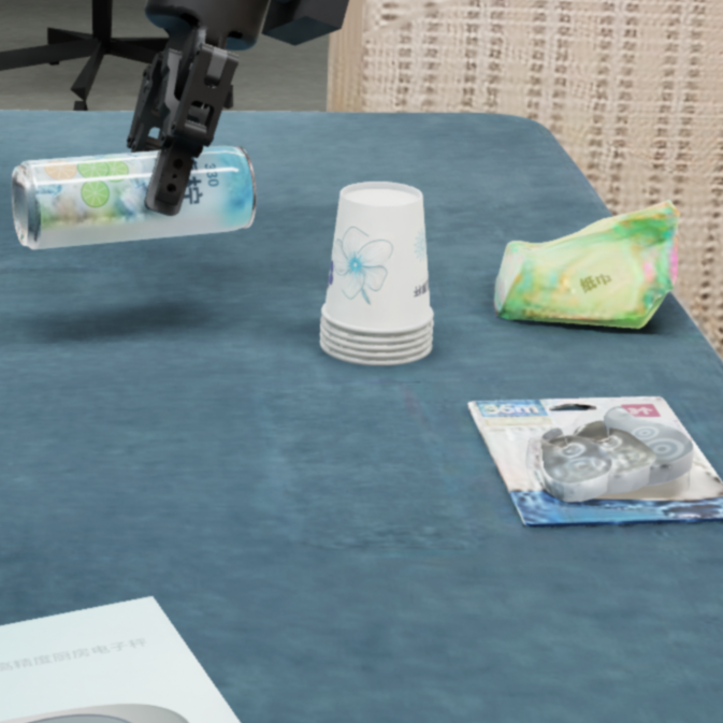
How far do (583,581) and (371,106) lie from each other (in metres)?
0.962

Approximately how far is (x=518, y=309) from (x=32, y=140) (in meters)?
0.568

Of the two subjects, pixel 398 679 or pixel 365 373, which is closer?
pixel 398 679

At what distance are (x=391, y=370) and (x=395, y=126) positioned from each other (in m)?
0.587

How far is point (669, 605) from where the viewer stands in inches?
39.67

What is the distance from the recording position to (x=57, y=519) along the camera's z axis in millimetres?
1077

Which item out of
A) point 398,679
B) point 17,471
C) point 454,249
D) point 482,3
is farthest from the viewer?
point 482,3

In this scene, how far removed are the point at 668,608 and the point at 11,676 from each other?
0.381 m

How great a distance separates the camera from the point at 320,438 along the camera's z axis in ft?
3.885

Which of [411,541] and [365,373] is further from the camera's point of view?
[365,373]

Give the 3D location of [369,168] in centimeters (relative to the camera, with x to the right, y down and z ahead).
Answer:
(0.6, -16.2, 170.6)

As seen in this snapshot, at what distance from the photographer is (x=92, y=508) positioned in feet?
3.577

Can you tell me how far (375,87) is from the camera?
6.271ft

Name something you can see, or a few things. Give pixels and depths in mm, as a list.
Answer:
- white paper cups (358, 335): 1289 mm
- paper cup (323, 347): 1313 mm
- drink can (78, 202): 1260 mm

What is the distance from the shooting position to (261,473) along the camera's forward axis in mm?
1138

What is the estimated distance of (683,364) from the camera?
4.296 feet

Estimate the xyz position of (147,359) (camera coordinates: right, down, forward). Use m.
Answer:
(-0.135, -0.001, 1.292)

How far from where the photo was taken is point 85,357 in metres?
1.292
